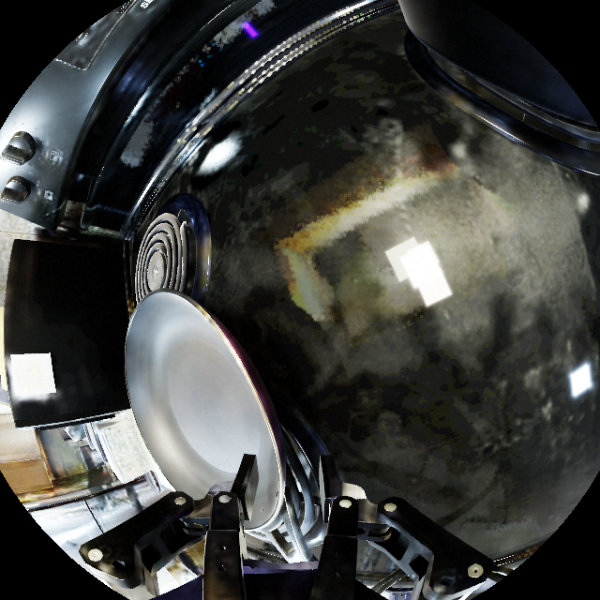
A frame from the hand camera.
> The surface at (481, 265) is how far from the stove burner coil at pixel (175, 263)?
a) 415 mm
b) 676 mm
c) 255 mm
c)
> Is the surface at (386, 322) in front of the stove burner coil at pixel (175, 263), as seen from the camera?
a) Yes
b) No
a)
> What distance separates the surface at (248, 261) from the camera?
a) 182 mm
b) 89 mm
a)
> which is nearer, the surface at (322, 216) or the surface at (543, 294)
a) the surface at (543, 294)
b) the surface at (322, 216)
a)
> Need the farther of the surface at (224, 167) and the surface at (481, 265) from the camera.
a) the surface at (481, 265)
b) the surface at (224, 167)
b)
